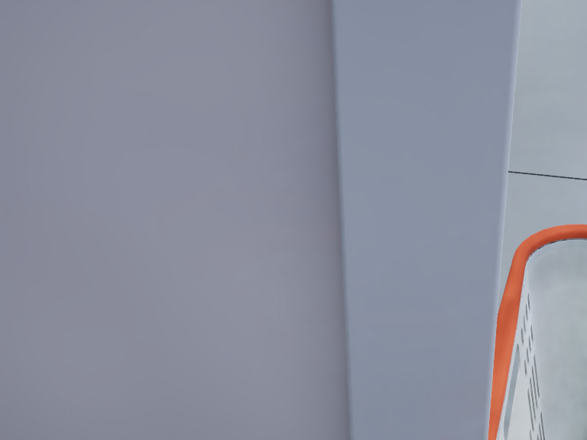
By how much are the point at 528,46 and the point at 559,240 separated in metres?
0.934

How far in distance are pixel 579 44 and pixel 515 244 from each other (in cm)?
62.0

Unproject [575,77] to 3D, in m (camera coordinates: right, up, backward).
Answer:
(0.468, 0.237, -1.480)

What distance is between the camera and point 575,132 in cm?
133.5

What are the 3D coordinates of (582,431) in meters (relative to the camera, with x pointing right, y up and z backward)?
(0.266, -0.195, -0.820)

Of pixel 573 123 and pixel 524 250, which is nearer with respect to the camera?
pixel 524 250

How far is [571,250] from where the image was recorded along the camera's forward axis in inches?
29.14

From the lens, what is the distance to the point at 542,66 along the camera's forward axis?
59.80 inches

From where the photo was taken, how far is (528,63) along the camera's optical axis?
1531 millimetres

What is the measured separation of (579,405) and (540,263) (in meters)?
0.161

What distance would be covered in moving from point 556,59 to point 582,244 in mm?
884

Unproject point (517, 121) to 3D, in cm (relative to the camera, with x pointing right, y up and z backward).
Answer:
(34.5, 15.1, -137.0)

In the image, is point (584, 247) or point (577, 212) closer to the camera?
point (584, 247)

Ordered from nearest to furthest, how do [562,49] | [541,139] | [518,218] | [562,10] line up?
[518,218] < [541,139] < [562,49] < [562,10]

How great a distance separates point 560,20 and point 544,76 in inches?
9.61

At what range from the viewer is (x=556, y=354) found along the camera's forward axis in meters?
0.781

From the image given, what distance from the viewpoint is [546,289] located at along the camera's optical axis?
0.748 meters

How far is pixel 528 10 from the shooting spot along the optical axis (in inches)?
67.72

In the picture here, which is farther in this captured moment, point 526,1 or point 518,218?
point 526,1

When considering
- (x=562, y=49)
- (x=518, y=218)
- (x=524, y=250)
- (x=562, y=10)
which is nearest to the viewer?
(x=524, y=250)

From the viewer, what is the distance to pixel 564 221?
3.780 feet

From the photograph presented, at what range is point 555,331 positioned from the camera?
30.32 inches

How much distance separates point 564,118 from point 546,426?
69.4cm
